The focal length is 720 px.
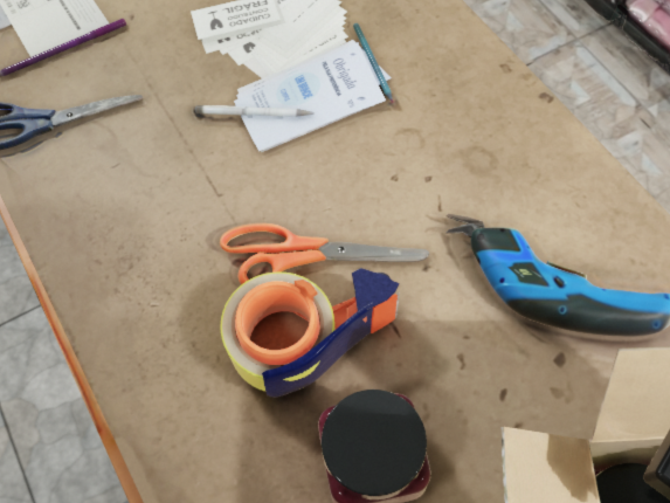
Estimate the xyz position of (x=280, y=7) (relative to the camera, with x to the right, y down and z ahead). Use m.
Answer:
(-0.068, -0.303, 0.893)

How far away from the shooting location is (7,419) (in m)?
1.65

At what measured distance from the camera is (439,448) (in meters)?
0.64

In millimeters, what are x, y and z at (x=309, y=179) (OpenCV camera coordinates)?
(-28, -78, 779)

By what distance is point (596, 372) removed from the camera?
2.195ft

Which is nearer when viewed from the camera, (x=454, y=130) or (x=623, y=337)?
(x=623, y=337)

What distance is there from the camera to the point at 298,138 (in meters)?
0.80

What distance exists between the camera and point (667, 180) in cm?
187.6

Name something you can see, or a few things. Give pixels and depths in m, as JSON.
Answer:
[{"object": "thank you card", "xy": [331, 76], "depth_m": 0.833}, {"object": "blue electric scissors", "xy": [534, 293], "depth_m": 0.666}, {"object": "shipping label", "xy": [35, 1], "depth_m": 0.911}]

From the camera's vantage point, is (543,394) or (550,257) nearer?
(543,394)

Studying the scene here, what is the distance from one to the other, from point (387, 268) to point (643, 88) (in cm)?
160.3

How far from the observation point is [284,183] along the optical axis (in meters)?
0.78

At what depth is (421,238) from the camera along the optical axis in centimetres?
74.1

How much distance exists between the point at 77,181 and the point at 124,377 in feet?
0.77

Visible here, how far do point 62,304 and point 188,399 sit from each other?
16.7 centimetres

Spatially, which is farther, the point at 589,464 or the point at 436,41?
the point at 436,41

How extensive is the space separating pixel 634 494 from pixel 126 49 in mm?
723

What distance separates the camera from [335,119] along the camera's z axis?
2.655 feet
